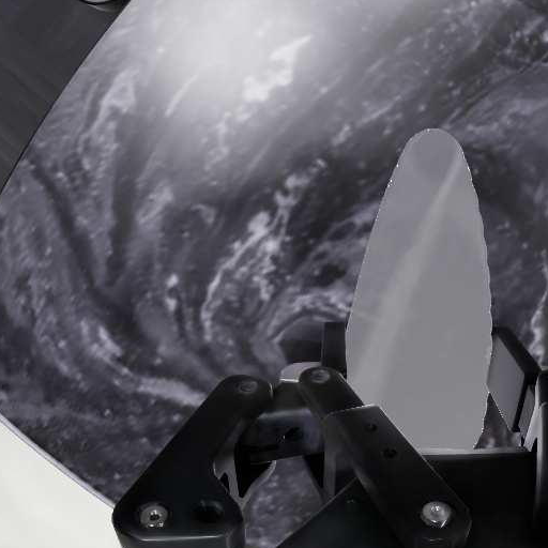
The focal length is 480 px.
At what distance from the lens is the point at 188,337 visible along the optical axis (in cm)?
17.3

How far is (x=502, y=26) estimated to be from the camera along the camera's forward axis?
129mm

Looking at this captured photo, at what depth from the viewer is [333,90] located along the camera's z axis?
14.2 cm

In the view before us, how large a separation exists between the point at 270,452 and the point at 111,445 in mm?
107

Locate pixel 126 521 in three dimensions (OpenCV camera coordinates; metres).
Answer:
(-0.027, 0.042, 0.074)

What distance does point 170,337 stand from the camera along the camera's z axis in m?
0.17

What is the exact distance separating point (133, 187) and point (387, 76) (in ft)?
0.30

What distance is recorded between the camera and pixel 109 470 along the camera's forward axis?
0.652ft

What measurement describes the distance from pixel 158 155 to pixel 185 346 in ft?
0.23

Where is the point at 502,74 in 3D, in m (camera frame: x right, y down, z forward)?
(0.072, -0.066, 0.134)

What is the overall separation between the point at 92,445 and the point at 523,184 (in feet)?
0.67

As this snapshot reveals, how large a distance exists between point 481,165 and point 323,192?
53 mm

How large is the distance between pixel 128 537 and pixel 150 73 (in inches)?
5.31

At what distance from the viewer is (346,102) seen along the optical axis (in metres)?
0.14

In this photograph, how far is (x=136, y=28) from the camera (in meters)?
0.14

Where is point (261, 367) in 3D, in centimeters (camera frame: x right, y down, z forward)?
(-0.5, 3.4, 17.4)

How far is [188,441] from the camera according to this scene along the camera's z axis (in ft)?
0.32

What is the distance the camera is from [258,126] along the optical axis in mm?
148
